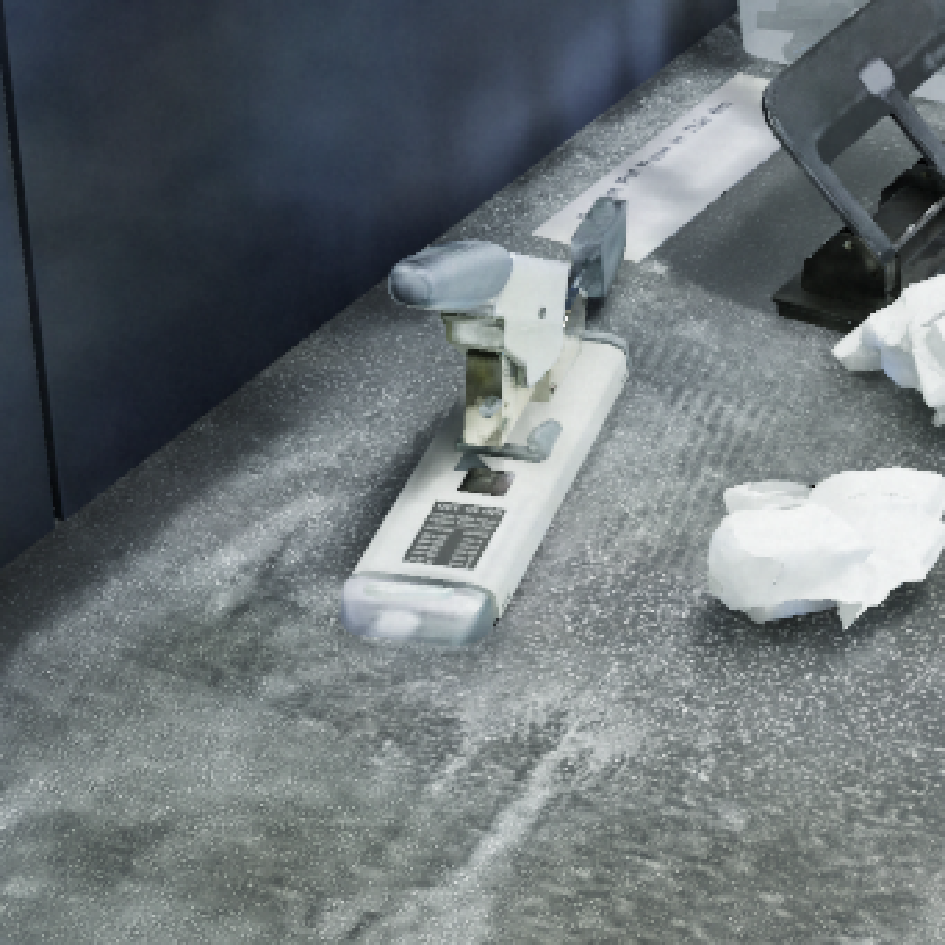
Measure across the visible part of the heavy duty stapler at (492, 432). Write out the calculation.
Real size: about 22.2 cm
Opposite edges: (460, 645), (519, 255)
Size in pixels = sqrt((519 - 460)^2 + (645 - 255)^2) = 394 px
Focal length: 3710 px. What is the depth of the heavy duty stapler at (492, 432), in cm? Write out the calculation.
Depth = focal length * real size / size in pixels = 3710 * 22.2 / 394 = 209.0 cm
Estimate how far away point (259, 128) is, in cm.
220.7
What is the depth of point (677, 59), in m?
2.65
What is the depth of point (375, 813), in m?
1.89
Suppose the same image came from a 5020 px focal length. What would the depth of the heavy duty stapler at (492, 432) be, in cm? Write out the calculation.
Depth = focal length * real size / size in pixels = 5020 * 22.2 / 394 = 282.9 cm
